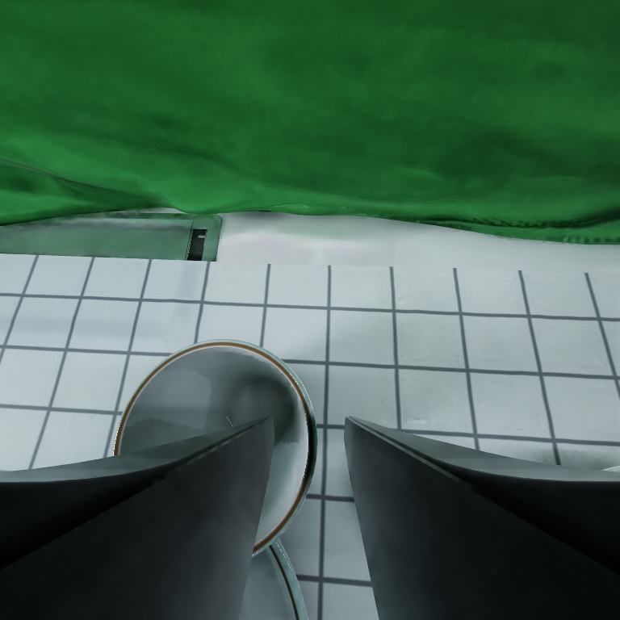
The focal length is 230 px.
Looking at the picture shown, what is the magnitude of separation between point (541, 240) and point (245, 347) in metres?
0.232

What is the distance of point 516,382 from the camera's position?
0.156 m

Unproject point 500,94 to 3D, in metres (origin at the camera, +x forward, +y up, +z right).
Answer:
(0.108, 0.099, 0.088)

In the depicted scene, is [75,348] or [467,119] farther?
[75,348]

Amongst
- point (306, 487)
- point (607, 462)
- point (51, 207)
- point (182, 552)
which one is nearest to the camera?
point (182, 552)

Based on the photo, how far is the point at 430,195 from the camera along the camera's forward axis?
14.4cm

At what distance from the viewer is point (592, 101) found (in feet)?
0.340

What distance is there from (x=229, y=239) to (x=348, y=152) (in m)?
0.109

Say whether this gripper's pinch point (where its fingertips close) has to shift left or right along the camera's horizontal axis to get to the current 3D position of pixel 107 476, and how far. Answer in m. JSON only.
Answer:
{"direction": "left", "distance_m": 0.017}

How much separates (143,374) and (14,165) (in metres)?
0.189

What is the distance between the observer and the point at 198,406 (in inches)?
5.06

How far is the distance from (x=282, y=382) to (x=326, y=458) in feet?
0.182

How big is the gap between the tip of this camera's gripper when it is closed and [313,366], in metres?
0.073

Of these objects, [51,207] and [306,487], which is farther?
[51,207]

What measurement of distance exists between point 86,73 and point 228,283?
12.3cm

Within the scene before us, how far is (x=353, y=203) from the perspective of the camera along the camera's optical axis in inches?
6.69

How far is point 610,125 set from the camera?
0.115m

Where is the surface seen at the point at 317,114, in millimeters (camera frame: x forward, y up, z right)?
(129, 108, 4)

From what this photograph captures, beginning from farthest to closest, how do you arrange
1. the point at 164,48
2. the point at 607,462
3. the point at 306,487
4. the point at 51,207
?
the point at 51,207 > the point at 607,462 > the point at 164,48 > the point at 306,487

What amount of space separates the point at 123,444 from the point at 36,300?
7.06 inches

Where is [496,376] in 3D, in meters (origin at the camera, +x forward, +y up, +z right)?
(0.157, -0.045, 0.125)

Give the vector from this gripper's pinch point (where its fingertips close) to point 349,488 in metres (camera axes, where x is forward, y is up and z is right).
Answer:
(0.053, -0.064, 0.024)

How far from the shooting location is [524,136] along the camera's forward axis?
134 mm

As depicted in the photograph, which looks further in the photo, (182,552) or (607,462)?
(607,462)

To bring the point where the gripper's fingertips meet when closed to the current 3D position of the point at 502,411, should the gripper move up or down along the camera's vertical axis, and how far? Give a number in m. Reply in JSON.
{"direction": "down", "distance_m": 0.021}

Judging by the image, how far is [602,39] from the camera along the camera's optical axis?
3.24 inches

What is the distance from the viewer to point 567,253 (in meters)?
0.179
